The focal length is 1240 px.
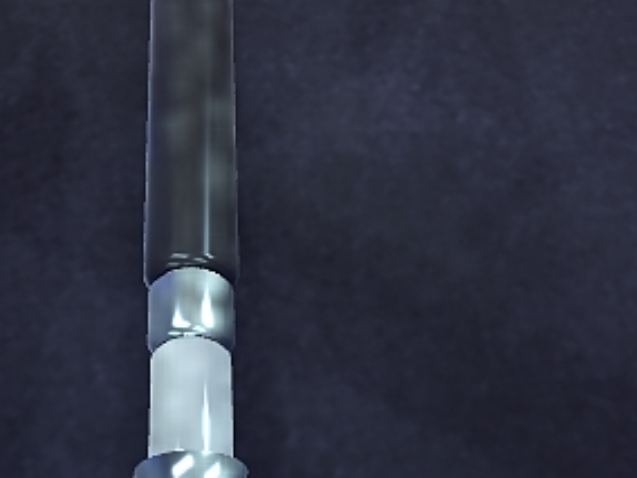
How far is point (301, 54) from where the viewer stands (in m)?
0.196

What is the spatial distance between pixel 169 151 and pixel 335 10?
7.6cm

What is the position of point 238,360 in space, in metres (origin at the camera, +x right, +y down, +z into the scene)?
(-0.011, 0.016, 0.169)

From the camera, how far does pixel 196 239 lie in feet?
0.414

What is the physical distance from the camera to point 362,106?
0.627 ft

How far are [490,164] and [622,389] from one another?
39 millimetres

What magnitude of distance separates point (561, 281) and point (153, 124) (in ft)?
0.223

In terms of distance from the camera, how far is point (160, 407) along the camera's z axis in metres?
0.118

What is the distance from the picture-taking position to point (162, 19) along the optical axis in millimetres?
145

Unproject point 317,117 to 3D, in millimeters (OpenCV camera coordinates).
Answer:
(0, -19, 190)

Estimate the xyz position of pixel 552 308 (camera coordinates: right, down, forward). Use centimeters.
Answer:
(3.2, 1.0, 17.4)

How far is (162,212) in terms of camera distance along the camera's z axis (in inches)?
5.08

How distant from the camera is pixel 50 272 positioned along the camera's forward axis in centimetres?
17.5

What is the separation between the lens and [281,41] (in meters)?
0.198

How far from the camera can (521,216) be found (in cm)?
18.2
